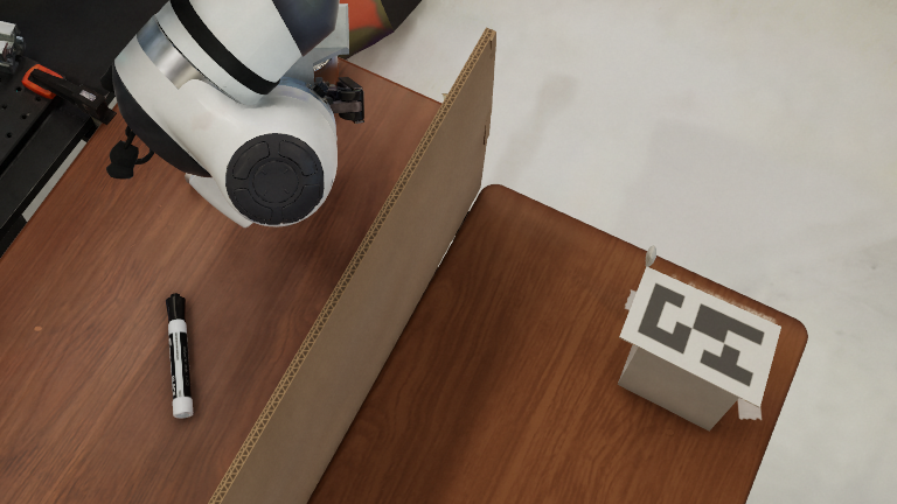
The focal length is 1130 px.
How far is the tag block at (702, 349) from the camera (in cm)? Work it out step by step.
True size ≈ 14.6 cm
Opposite edges: (629, 312), (766, 381)
Size in pixels = √((766 - 629)² + (381 - 312)²) = 153 px
Distance from the camera = focal length × true size / size in pixels = 1130 × 14.6 / 153 = 107.8 cm
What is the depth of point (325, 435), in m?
1.084
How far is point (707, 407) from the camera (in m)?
1.137
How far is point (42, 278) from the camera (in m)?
1.095
